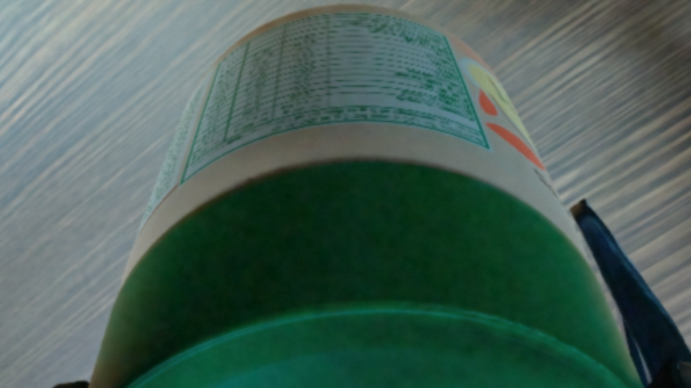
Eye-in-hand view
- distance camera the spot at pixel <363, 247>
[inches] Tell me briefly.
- 3 inches, roughly.
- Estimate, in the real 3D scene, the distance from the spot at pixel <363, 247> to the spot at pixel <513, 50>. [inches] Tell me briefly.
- It's about 7 inches.
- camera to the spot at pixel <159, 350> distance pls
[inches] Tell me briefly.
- 3 inches from the camera.
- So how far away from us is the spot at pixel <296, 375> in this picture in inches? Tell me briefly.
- It's roughly 3 inches from the lens.
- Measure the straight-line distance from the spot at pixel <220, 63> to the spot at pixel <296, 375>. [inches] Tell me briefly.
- About 3 inches.
